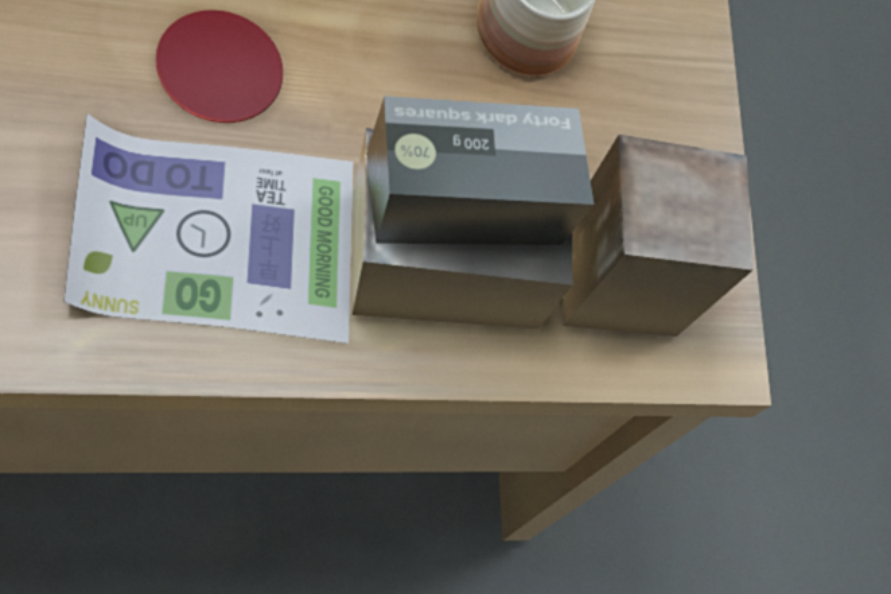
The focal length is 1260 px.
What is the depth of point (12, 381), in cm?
83.3
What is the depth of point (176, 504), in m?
1.561
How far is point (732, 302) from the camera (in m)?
1.020
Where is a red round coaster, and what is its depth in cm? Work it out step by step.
Pixel: (242, 84)
Opposite edges: (156, 66), (282, 66)
Apparent size = 282 - 156 = 126 px
True size ≈ 8.8 cm
Depth = focal length · true size / apparent size = 1260 · 8.8 / 126 = 88.0 cm
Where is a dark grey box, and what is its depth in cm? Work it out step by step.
Pixel: (512, 197)
Opposite edges: (367, 169), (589, 171)
Apparent size = √((589 - 367)² + (171 - 169)²) = 222 px
True size ≈ 14.3 cm
Depth = focal length · true size / apparent size = 1260 · 14.3 / 222 = 81.2 cm
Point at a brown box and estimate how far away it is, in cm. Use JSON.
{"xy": [677, 237], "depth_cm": 84.9}
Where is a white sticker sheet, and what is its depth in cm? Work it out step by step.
Pixel: (211, 231)
Opposite edges: (74, 211), (351, 246)
Apparent size = √((351 - 74)² + (246 - 211)²) = 279 px
True size ≈ 18.6 cm
Depth = focal length · true size / apparent size = 1260 · 18.6 / 279 = 84.0 cm
